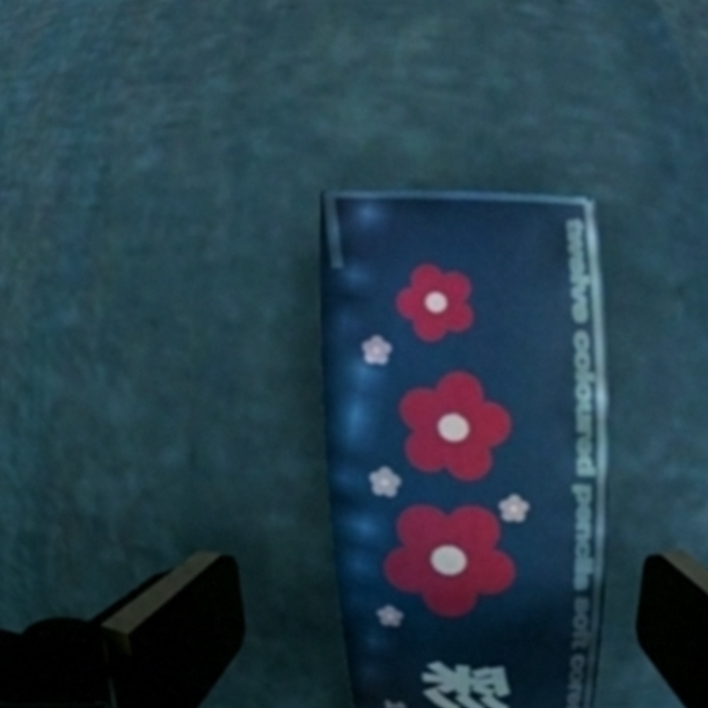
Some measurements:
Query: need distance the dark blue box near [412, 316] to the spot at [553, 658]
Result: Around 0.076 meters
Query: need distance the spot at [339, 397] to the spot at [543, 231]
Result: Around 0.049 meters
Query: need distance the spot at [578, 390] to the spot at [115, 627]
Result: Around 0.085 meters
Query: need distance the spot at [525, 465] to the spot at [583, 302]
Result: Around 0.032 meters
Query: Depth to the dark blue box near [412, 316], please.
Result: Around 0.087 meters
Query: The spot at [543, 231] — depth?
Result: Around 0.083 meters
Query: So how far away from us is the spot at [339, 397] in this picture?
Result: Around 0.089 meters
